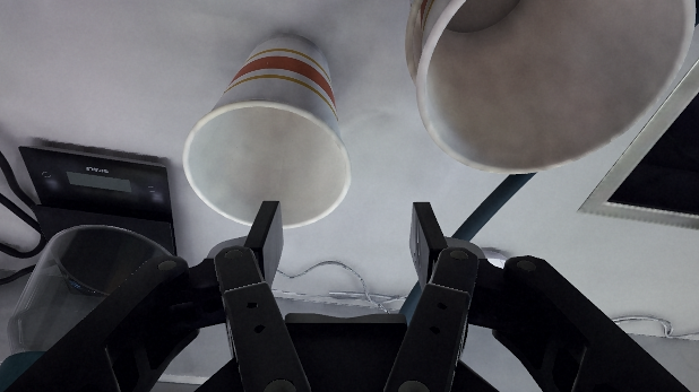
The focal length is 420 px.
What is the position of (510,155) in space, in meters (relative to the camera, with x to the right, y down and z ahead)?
(0.068, -0.017, 0.178)

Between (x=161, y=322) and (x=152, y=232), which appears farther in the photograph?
(x=152, y=232)

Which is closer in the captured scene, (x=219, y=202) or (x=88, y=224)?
(x=219, y=202)

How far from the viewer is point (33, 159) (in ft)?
1.12

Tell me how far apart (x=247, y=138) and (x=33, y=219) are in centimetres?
26.3

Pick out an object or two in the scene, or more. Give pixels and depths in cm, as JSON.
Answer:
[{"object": "black scale", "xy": [145, 212], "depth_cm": 38.3}, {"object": "paper cup", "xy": [265, 131], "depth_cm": 30.0}, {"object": "dark teal cable", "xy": [517, 181], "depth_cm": 20.4}]

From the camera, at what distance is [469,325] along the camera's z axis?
52.6 cm

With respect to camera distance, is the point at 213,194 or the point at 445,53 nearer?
the point at 445,53

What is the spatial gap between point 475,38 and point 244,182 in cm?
16.2

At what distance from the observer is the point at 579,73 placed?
0.18 metres

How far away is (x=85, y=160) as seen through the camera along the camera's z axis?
13.48 inches

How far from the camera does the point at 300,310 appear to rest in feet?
1.63

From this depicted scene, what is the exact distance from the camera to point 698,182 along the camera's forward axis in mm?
457

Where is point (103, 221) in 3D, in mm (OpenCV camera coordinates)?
(-219, 23, 372)

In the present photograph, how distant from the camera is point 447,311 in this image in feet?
0.33

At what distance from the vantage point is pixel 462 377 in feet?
0.30

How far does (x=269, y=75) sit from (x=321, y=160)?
0.222 feet

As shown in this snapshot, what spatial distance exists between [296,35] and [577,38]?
17.4 centimetres
